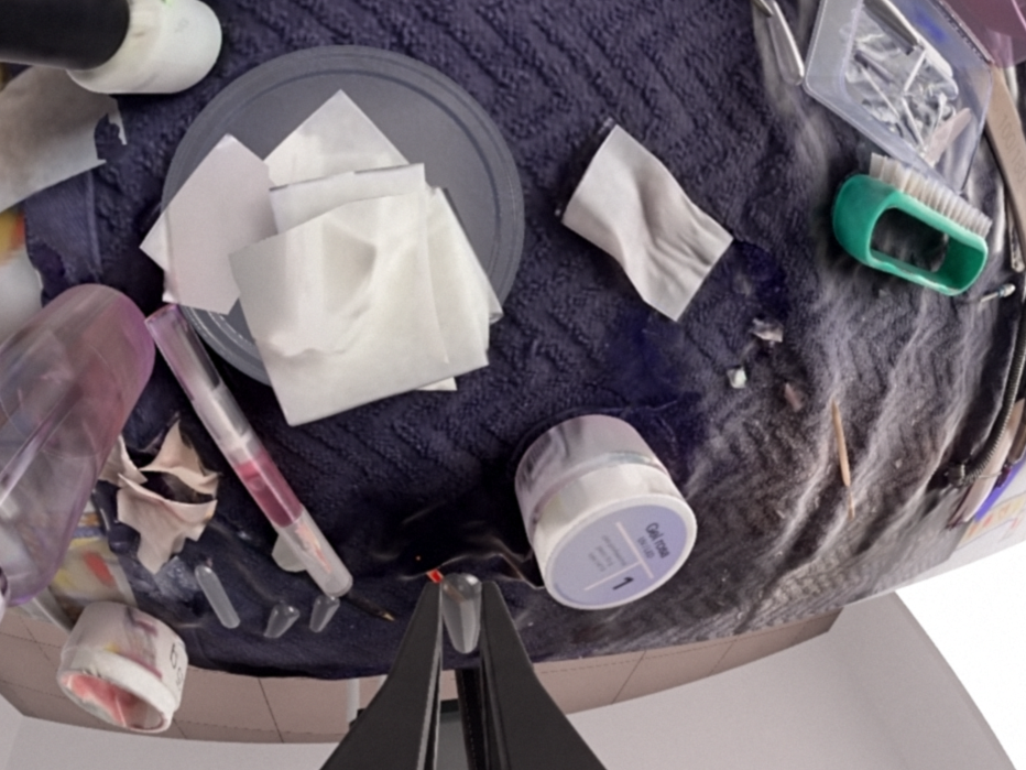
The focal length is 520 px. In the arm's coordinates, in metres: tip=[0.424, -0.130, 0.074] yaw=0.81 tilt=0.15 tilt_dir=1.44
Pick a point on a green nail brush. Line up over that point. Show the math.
Green nail brush: pixel (941, 215)
Going straight down, the gripper lands at: (436, 441)
Gap right in the picture: about 0.183 m
Gap up in the picture: about 0.096 m
Picture right, in the arm's axes = (cos(yaw), sin(yaw)) = (cos(0.81), sin(0.81)) = (0.689, 0.724)
Picture up, in the arm's axes = (-sin(yaw), cos(yaw)) = (-0.724, 0.689)
Move = gap right * picture right + gap up * picture up = 0.183 * (0.689, 0.724) + 0.096 * (-0.724, 0.689) = (0.057, 0.199) m
Target = tip + move = (0.424, -0.130) + (0.057, 0.199) = (0.481, 0.069) m
Distance to move = sqrt(0.057^2 + 0.199^2) = 0.207 m
Already lined up (within 0.02 m)? 0.207 >= 0.02, so no
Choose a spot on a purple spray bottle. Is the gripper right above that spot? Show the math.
Purple spray bottle: pixel (63, 391)
Going straight down, the gripper lands at: (436, 441)
Gap right in the picture: about -0.085 m
Gap up in the picture: about 0.054 m
Picture right, in the arm's axes = (cos(yaw), sin(yaw)) = (cos(0.81), sin(0.81)) = (0.689, 0.724)
Picture up, in the arm's axes = (-sin(yaw), cos(yaw)) = (-0.724, 0.689)
Move = gap right * picture right + gap up * picture up = -0.085 * (0.689, 0.724) + 0.054 * (-0.724, 0.689) = (-0.098, -0.024) m
Target = tip + move = (0.424, -0.130) + (-0.098, -0.024) = (0.326, -0.154) m
Distance to move = sqrt((-0.098)^2 + (-0.024)^2) = 0.101 m
Lined up (within 0.02 m)? 0.101 >= 0.02, so no
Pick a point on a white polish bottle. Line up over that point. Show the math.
White polish bottle: pixel (177, 43)
Going straight down, the gripper lands at: (436, 441)
Gap right in the picture: about -0.056 m
Gap up in the picture: about 0.123 m
Picture right, in the arm's axes = (cos(yaw), sin(yaw)) = (cos(0.81), sin(0.81)) = (0.689, 0.724)
Picture up, in the arm's axes = (-sin(yaw), cos(yaw)) = (-0.724, 0.689)
Move = gap right * picture right + gap up * picture up = -0.056 * (0.689, 0.724) + 0.123 * (-0.724, 0.689) = (-0.128, 0.044) m
Target = tip + move = (0.424, -0.130) + (-0.128, 0.044) = (0.296, -0.086) m
Distance to move = sqrt((-0.128)^2 + 0.044^2) = 0.135 m
Already lined up (within 0.02 m)? 0.135 >= 0.02, so no
